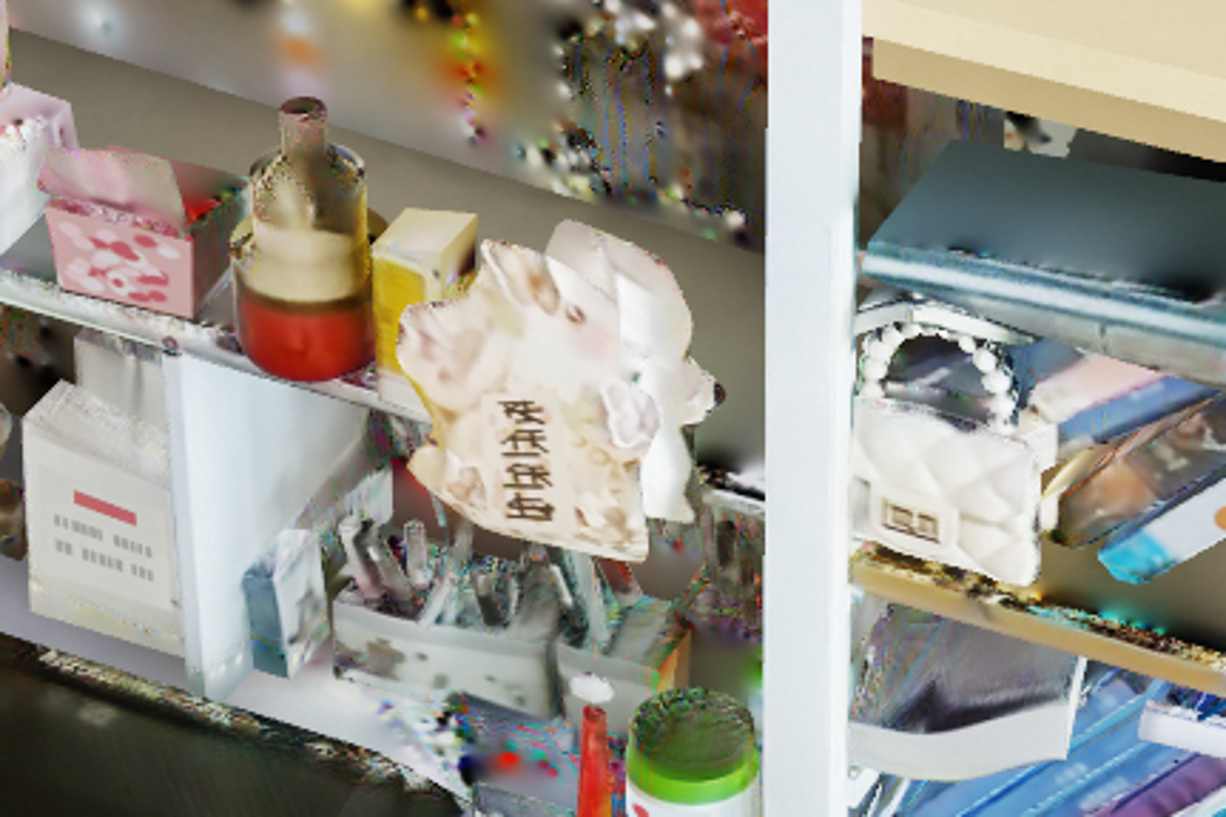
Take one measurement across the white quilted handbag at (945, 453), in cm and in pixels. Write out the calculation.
Real span ≈ 9.4 cm
Opposite edges: (853, 451), (1037, 455)
Span in the image = √((1037 - 853)² + (455 - 451)²) = 184 px
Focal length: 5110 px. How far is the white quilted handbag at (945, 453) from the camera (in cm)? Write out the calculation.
Distance from the camera = focal length · real span / span in the image = 5110 · 9.4 / 184 = 261.1 cm
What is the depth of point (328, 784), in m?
2.851
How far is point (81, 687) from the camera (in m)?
2.928
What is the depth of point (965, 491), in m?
2.525
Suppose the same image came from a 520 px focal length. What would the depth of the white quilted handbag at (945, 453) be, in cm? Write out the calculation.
Distance from the camera = focal length · real span / span in the image = 520 · 9.4 / 184 = 26.6 cm
